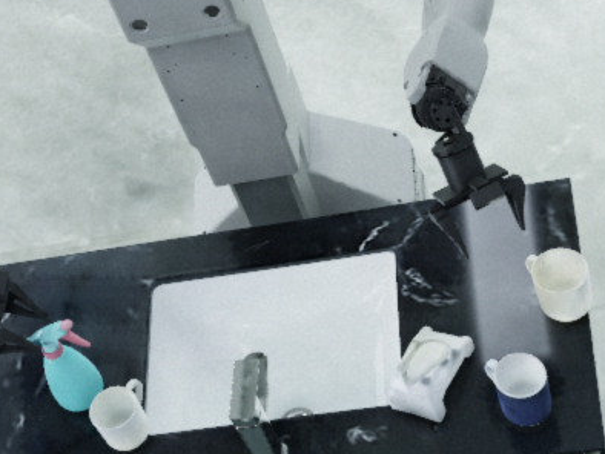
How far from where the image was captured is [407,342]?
249.4 centimetres

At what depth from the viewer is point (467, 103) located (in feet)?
7.411

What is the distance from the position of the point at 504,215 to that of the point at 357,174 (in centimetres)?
73.7

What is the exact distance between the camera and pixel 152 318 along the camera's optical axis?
267.4 centimetres

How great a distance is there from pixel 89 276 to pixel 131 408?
0.310 metres

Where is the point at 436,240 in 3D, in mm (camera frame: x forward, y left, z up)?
(2600, -220, -22)

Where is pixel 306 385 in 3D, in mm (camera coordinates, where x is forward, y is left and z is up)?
(2683, -7, -271)

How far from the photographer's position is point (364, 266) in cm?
266.1

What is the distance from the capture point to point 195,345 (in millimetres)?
2730

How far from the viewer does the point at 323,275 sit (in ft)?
8.792

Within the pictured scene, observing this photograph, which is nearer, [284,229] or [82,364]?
[82,364]

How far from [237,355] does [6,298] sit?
1.573 feet

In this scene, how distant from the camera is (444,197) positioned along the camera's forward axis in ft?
7.422

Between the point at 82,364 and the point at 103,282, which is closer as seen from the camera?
the point at 82,364

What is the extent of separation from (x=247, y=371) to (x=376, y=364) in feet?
1.215

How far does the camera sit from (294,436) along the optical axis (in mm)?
2441

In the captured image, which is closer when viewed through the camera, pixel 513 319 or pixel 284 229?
pixel 513 319
